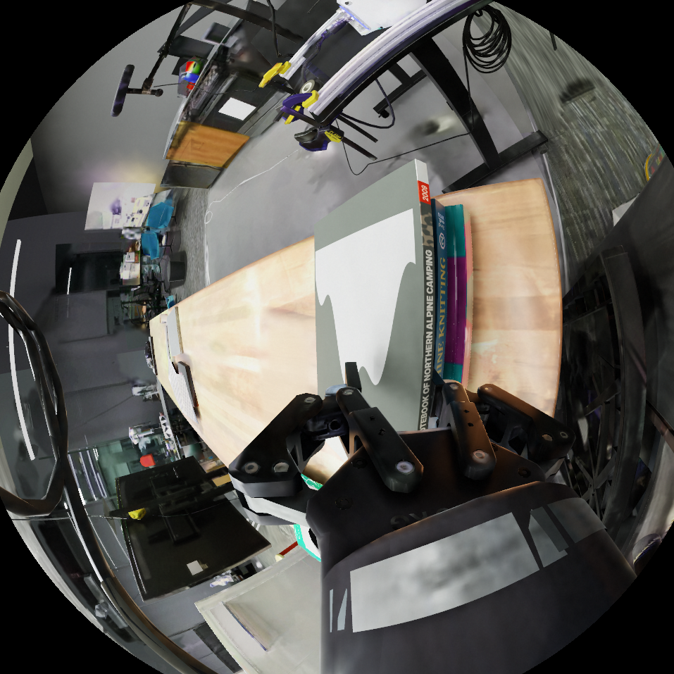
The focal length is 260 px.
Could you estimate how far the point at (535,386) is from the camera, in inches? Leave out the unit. 6.4
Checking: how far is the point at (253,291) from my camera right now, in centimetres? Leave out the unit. 45.4
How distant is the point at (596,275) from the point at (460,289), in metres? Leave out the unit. 0.317
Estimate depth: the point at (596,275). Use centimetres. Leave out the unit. 24.8
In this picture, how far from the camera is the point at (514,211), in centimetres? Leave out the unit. 15.9
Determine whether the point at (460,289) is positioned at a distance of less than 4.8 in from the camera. No
